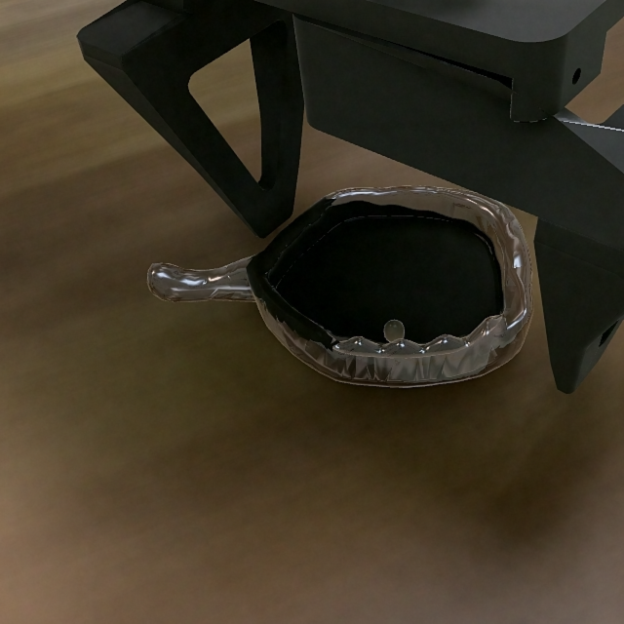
How far away does pixel (192, 2) sit from the point where this was shot (centimetres)? -> 19.5 cm.
How far away does the dish at (413, 250) sit from the point where this was shot (centimetres)? -> 24.2 cm.
How far away does pixel (56, 411) sit from the point where this was shot (centimetres)? -> 22.8 cm.
